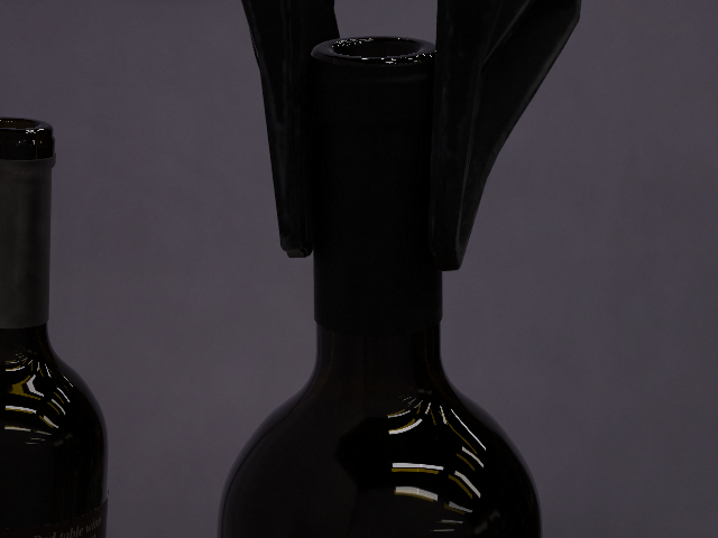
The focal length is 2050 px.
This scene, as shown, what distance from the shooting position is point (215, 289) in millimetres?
917

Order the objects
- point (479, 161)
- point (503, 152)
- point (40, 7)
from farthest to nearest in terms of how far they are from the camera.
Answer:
point (503, 152) → point (40, 7) → point (479, 161)

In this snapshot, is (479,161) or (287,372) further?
(287,372)

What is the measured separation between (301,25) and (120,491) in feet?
1.75

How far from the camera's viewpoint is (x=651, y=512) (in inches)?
38.85

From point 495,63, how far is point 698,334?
0.53 m

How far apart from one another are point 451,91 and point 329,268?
47 mm

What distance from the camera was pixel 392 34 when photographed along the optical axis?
90.5cm

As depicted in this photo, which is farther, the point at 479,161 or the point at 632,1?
the point at 632,1

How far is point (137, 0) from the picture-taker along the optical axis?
2.884 ft

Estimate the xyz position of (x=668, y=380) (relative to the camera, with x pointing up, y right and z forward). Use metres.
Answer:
(-0.053, 0.146, 0.972)

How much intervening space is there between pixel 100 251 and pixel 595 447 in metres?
0.25

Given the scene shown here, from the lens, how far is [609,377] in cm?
96.5

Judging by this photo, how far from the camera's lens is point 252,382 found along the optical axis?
93.1 centimetres

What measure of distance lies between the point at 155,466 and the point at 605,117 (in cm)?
25.9

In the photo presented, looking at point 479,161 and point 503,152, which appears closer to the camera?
point 479,161

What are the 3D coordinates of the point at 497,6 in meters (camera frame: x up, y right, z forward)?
(0.054, 0.028, 0.420)

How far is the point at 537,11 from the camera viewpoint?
1.547 feet

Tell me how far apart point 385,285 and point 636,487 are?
0.57 m

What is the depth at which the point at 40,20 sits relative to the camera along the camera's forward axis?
87.3cm

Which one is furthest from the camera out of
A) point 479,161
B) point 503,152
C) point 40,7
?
point 503,152

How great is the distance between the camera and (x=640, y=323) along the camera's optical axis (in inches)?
37.86

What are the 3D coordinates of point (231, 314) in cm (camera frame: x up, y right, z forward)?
(-2.0, -5.7, 92.1)
